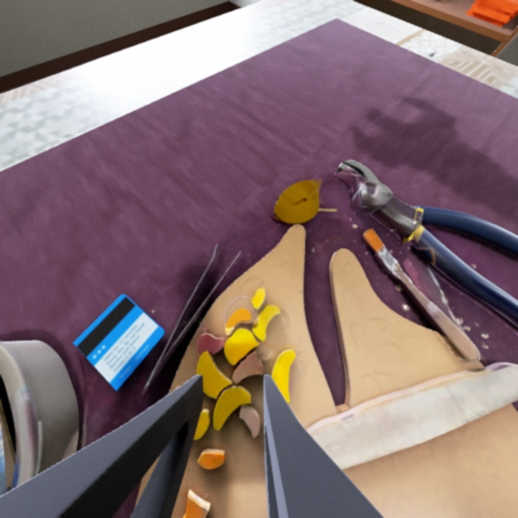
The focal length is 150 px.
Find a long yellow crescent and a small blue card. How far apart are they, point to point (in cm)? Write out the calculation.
Long yellow crescent: pixel (211, 371), depth ≈ 11.1 cm
Small blue card: pixel (111, 333), depth ≈ 12.5 cm
Difference across the image ≈ 8.8 cm
Depth difference = 12.5 - 11.1 = 1.4 cm
Distance = √(difference across the image² + depth difference²) = √(8.8² + 1.4²) = 8.9 cm
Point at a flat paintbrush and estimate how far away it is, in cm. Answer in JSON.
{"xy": [386, 259], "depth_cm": 14.4}
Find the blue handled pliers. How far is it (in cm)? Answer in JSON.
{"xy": [405, 215], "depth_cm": 15.4}
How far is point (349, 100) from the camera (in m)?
0.233
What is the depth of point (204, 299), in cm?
13.8
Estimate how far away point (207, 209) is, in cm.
16.8
